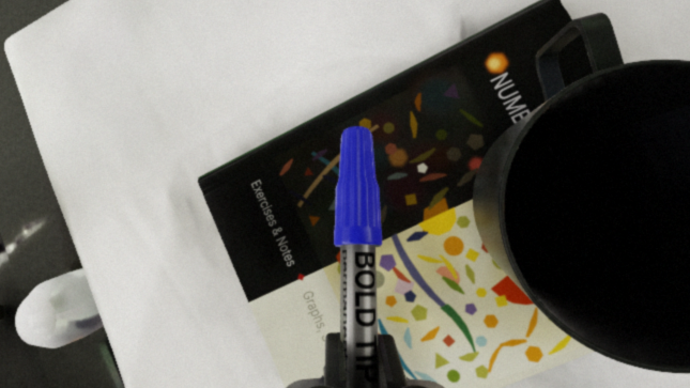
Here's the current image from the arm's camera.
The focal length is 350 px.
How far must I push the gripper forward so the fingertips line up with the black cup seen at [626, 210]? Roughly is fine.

8cm

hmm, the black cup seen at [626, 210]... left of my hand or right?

right

